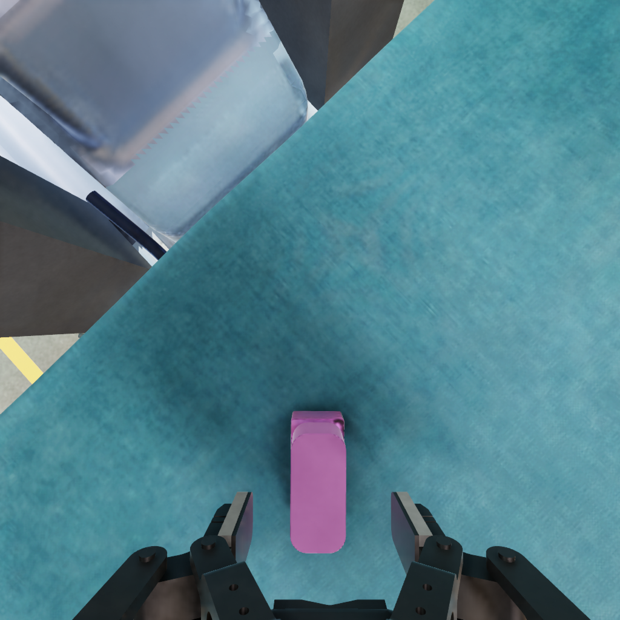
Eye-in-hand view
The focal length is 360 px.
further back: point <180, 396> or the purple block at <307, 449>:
Point <180, 396>
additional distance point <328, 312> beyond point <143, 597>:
12.0cm
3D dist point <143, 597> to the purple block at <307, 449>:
9.2cm
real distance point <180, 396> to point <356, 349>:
11.2cm
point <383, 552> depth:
22.0cm
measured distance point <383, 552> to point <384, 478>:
4.4cm
